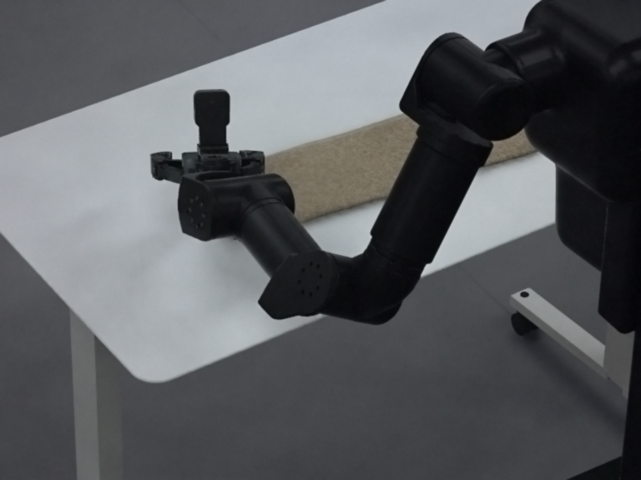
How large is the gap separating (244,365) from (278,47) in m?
0.813

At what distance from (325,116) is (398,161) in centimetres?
16.2

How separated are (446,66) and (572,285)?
1.845 meters

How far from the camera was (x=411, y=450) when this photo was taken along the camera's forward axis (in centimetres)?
508.8

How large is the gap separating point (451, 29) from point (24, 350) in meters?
1.075

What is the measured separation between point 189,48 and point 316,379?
1.054 m

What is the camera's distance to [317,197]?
14.159ft

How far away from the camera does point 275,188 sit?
154.98 inches

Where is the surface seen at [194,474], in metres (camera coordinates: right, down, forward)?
(-0.210, 0.390, 5.035)

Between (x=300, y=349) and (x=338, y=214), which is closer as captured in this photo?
(x=338, y=214)

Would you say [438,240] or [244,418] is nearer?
[438,240]

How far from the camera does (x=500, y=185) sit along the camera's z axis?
4.365m

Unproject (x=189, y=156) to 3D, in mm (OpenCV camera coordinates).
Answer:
(-179, -114, 4127)

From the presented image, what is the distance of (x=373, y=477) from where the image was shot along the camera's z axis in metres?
5.032

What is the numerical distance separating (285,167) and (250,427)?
87.1 cm

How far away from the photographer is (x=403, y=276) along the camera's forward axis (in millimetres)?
3691

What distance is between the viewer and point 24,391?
17.061 feet

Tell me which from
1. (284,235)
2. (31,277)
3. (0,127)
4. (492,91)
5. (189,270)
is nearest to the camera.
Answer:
(492,91)

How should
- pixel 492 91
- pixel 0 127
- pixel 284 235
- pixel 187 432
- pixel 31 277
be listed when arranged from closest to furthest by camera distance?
pixel 492 91 < pixel 284 235 < pixel 187 432 < pixel 31 277 < pixel 0 127

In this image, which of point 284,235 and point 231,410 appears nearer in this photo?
point 284,235

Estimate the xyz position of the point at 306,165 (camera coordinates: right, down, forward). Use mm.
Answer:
(-20, -108, 4375)

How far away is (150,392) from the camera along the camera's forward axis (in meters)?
5.202

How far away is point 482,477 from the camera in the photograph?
16.522 ft
